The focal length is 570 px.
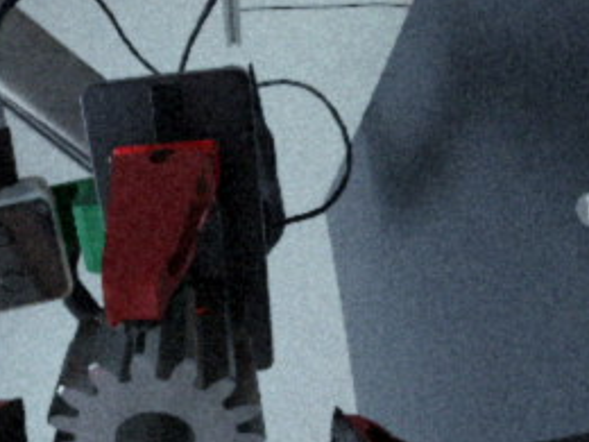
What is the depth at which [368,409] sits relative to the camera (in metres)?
0.991

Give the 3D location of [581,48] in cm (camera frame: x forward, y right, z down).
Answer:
(26.3, 15.1, -8.5)

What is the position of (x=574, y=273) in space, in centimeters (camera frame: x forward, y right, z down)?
(30.7, 16.4, 3.1)

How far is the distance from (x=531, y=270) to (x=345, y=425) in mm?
295

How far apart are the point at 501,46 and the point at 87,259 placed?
29.1cm

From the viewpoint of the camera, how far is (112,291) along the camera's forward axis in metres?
0.098

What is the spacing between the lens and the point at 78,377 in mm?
97

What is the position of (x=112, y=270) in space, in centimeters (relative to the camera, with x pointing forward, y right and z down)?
(10.2, -3.4, 1.0)

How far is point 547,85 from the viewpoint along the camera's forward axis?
304 millimetres

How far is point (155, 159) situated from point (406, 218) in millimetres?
511

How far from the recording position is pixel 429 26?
0.459 meters

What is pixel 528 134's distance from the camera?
0.337 metres

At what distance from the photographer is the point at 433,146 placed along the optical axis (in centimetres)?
50.9

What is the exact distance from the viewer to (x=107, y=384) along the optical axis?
0.094 meters

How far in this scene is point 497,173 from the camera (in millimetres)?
392
